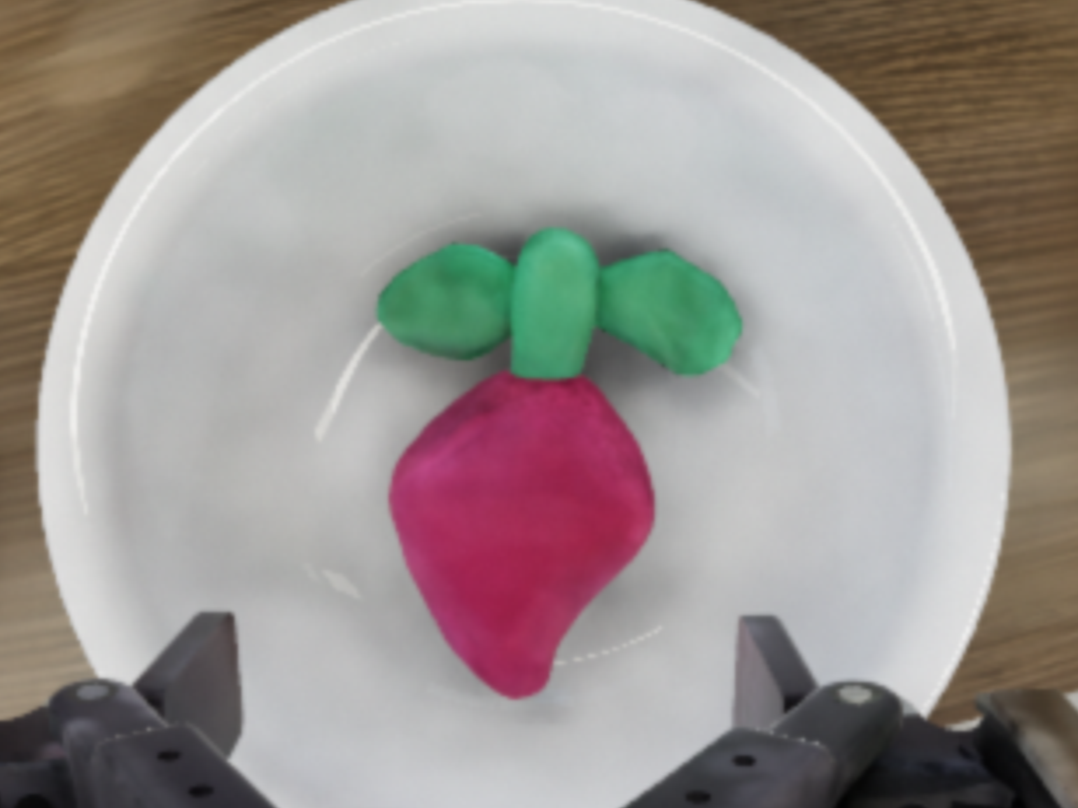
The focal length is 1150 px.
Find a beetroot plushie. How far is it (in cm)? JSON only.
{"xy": [495, 519], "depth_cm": 25.6}
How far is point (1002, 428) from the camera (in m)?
0.23
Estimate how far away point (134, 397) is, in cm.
24.5
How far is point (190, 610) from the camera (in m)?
0.26
